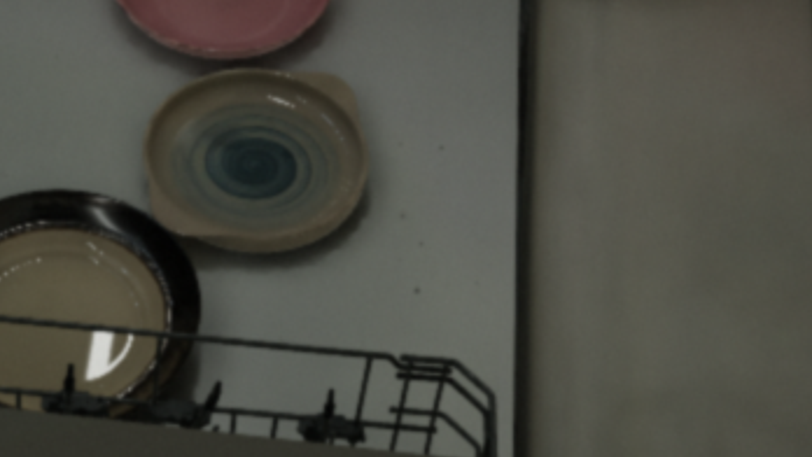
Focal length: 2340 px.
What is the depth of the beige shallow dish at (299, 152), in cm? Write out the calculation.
True span ≈ 18.7 cm
Opposite edges: (142, 159), (368, 159)
Span in the image = 368 − 142 = 226 px
Depth = focal length × true span / span in the image = 2340 × 18.7 / 226 = 193.6 cm
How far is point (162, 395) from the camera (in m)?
1.78
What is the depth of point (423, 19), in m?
2.10
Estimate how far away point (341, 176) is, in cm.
194.2
